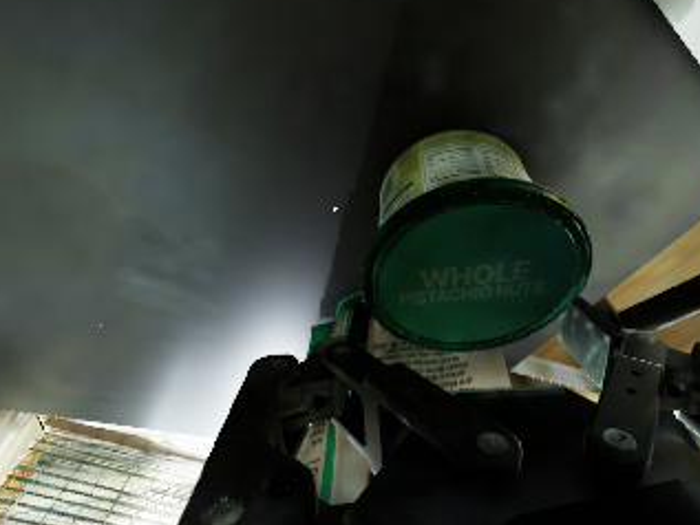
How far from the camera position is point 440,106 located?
0.556 feet

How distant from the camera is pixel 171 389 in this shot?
372mm

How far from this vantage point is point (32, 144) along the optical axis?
0.210 m

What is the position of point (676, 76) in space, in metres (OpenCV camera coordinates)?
(0.149, -0.084, 0.145)

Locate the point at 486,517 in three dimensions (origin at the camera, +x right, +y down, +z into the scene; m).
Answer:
(0.025, 0.045, 0.058)

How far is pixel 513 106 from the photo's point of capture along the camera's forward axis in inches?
6.47

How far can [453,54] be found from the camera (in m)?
0.155

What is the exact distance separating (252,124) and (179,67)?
0.112 ft

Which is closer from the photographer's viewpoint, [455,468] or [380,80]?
[455,468]

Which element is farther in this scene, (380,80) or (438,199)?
(380,80)

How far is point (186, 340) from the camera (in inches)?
12.39

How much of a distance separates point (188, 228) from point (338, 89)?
12.4 centimetres

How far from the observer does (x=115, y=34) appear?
0.170 metres

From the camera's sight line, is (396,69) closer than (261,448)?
No

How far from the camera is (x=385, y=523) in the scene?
0.061 m

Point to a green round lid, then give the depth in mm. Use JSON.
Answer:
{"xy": [431, 281], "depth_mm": 138}

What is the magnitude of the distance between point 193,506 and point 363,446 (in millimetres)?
49

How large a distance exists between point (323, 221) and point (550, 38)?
142mm
